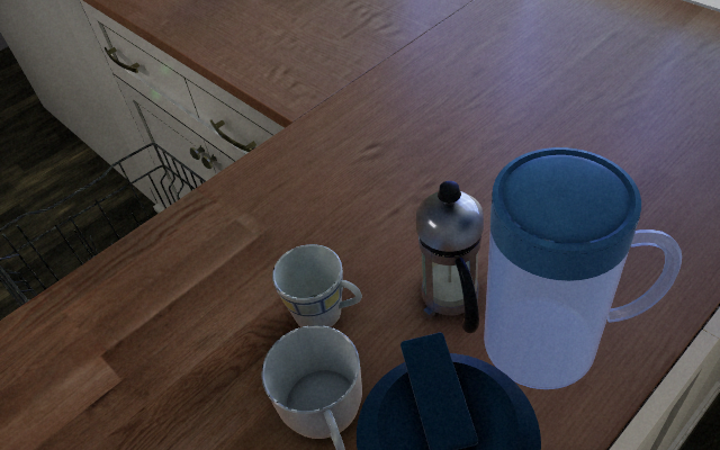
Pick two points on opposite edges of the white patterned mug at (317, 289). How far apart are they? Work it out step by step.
Actual size ≈ 10.2 cm
Edges: (291, 248), (337, 321)
Apparent size = √((337 - 291)² + (321 - 248)²) = 86 px
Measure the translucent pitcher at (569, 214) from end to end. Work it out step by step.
Actual size ≈ 12.0 cm
Edges: (490, 206), (638, 221)
Apparent size = √((638 - 490)² + (221 - 206)²) = 149 px
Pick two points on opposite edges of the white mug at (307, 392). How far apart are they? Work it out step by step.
Actual size ≈ 10.9 cm
Edges: (295, 430), (330, 327)
Apparent size = √((330 - 295)² + (430 - 327)²) = 109 px
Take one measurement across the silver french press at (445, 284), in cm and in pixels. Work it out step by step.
Actual size ≈ 6.4 cm
Edges: (422, 284), (478, 284)
Apparent size = 478 - 422 = 56 px
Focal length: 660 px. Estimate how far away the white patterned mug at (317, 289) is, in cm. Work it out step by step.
Distance = focal length × actual size / apparent size = 660 × 10.2 / 86 = 78.3 cm
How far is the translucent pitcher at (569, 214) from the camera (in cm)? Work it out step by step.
Distance = focal length × actual size / apparent size = 660 × 12.0 / 149 = 53.2 cm
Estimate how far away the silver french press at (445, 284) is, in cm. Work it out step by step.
Distance = focal length × actual size / apparent size = 660 × 6.4 / 56 = 75.4 cm
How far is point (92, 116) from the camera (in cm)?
218.7
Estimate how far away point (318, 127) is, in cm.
103.6
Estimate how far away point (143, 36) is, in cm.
131.6
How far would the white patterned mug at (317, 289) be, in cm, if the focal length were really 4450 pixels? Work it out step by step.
Distance = focal length × actual size / apparent size = 4450 × 10.2 / 86 = 527.8 cm
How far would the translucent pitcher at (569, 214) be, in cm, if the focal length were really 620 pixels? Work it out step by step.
Distance = focal length × actual size / apparent size = 620 × 12.0 / 149 = 49.9 cm
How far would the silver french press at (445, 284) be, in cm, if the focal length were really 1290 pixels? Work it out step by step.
Distance = focal length × actual size / apparent size = 1290 × 6.4 / 56 = 147.4 cm
